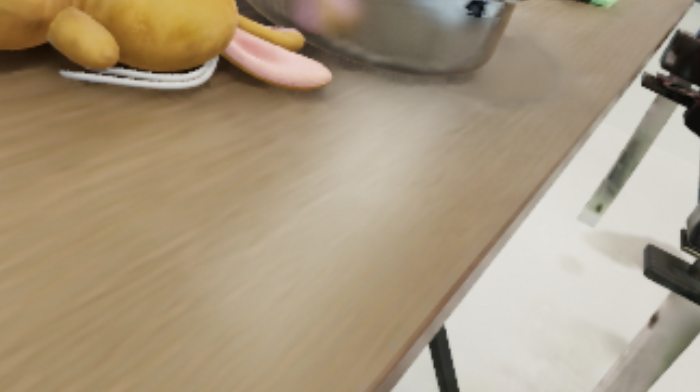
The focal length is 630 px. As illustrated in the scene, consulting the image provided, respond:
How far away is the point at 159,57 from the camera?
0.458 ft

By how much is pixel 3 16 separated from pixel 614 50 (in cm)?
23.7

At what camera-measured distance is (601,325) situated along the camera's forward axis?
4.010 ft

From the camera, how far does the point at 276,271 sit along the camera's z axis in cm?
10.8

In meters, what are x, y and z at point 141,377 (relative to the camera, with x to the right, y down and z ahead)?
(-0.026, 0.024, 0.087)

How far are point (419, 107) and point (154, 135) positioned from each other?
0.236 feet

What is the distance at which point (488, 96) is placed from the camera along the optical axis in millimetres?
191

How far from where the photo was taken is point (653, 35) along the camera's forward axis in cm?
31.6

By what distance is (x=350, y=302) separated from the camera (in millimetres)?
107

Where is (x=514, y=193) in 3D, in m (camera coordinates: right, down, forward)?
(0.041, 0.000, 0.150)

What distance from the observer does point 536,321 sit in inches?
46.63

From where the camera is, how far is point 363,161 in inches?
5.62

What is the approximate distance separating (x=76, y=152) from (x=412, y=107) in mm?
85

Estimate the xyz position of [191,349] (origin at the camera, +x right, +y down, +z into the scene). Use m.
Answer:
(-0.021, 0.022, 0.092)

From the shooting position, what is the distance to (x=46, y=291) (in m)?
0.094
